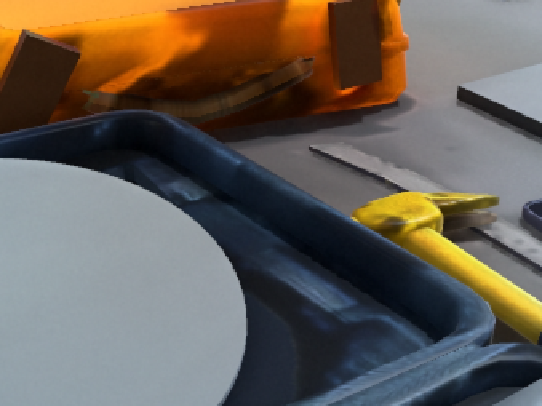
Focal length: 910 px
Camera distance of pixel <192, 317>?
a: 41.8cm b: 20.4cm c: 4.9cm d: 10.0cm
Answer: a
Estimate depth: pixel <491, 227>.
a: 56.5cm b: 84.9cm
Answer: a
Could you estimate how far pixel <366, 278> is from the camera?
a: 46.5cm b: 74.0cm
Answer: a
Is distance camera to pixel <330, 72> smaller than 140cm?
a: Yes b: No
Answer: a
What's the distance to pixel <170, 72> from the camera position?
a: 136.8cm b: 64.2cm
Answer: b
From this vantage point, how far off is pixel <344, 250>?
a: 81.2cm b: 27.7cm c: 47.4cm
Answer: c
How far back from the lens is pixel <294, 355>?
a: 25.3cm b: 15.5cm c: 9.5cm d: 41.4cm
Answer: d
